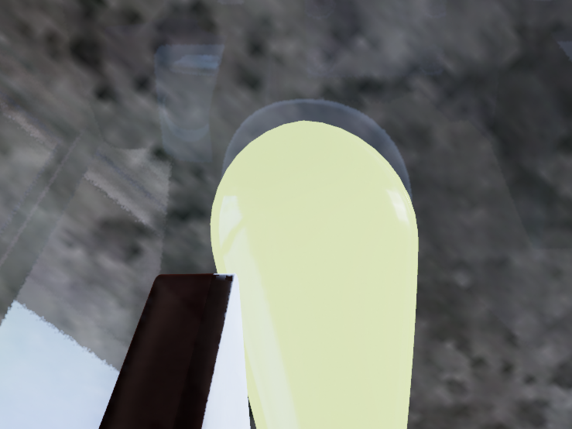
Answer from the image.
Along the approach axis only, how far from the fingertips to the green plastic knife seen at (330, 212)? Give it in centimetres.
0.9 cm
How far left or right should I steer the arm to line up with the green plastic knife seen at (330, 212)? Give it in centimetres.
1.0 cm left
